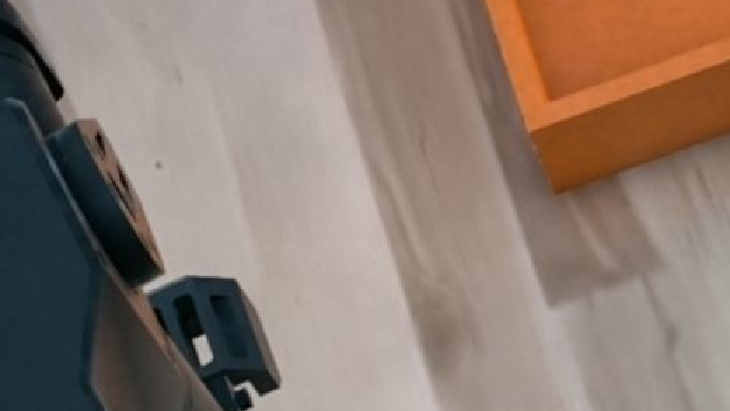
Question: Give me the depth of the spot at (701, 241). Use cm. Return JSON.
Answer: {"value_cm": 93.3}

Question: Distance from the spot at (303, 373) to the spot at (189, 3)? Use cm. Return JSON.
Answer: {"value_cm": 15.8}

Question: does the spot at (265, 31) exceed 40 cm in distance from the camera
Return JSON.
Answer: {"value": true}

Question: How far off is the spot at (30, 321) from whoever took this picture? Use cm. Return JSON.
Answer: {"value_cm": 52.8}

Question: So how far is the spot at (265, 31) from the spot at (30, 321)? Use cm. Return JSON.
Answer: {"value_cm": 49.8}

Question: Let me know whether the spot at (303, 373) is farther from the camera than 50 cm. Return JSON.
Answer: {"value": true}

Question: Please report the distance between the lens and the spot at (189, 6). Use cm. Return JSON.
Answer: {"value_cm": 103.2}

